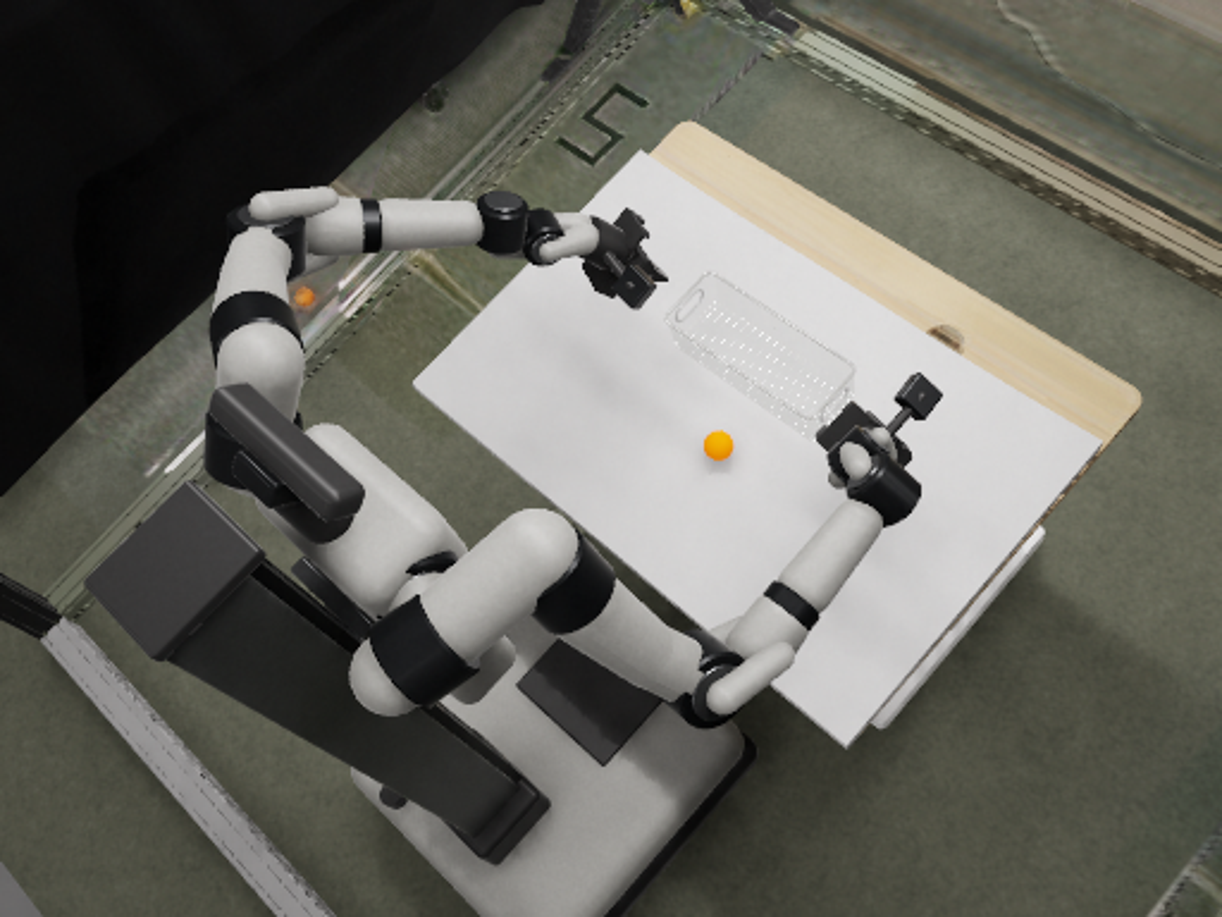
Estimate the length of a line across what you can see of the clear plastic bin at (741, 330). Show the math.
True size ~ 11.1 cm
Edges: (736, 388), (785, 320)
Apparent size = sqrt((785 - 736)**2 + (388 - 320)**2) = 84 px
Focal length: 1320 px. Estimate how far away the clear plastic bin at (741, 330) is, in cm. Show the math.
Distance from the camera = focal length * true size / apparent size = 1320 * 11.1 / 84 = 174.4 cm
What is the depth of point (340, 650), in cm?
133.1
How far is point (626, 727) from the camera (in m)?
2.045
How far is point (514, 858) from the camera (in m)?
2.000
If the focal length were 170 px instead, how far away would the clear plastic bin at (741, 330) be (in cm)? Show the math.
Distance from the camera = focal length * true size / apparent size = 170 * 11.1 / 84 = 22.5 cm
